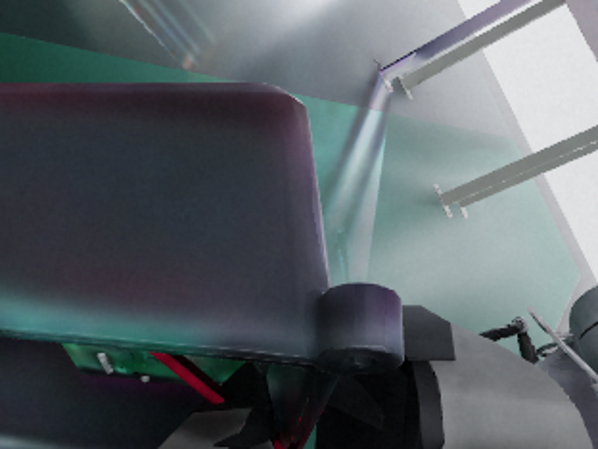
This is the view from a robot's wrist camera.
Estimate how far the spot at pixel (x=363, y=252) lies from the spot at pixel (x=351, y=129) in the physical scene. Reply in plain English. In the real scene, the spot at pixel (x=351, y=129) and the spot at pixel (x=363, y=252) are separated by 28.7 centimetres, point to point.
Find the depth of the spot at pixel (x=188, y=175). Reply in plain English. The camera is separated from the spot at pixel (x=188, y=175) by 7.7 centimetres.
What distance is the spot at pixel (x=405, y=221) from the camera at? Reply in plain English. The z-distance from the camera to the spot at pixel (x=405, y=221) is 123.2 centimetres.
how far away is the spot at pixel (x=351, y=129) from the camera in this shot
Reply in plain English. From the viewpoint of this photo, the spot at pixel (x=351, y=129) is 119.2 centimetres away.
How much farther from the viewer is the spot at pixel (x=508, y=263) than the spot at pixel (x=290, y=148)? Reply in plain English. The spot at pixel (x=508, y=263) sits deeper in the scene than the spot at pixel (x=290, y=148), by 175.8 centimetres.
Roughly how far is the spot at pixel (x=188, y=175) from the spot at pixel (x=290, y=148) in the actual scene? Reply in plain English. The spot at pixel (x=290, y=148) lies at a distance from the spot at pixel (x=188, y=175) of about 1.3 centimetres.
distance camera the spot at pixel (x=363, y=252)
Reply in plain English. The camera sees the spot at pixel (x=363, y=252) at a depth of 99.9 centimetres.
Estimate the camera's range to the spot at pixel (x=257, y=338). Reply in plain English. Looking through the camera, the spot at pixel (x=257, y=338) is about 6.7 centimetres away.
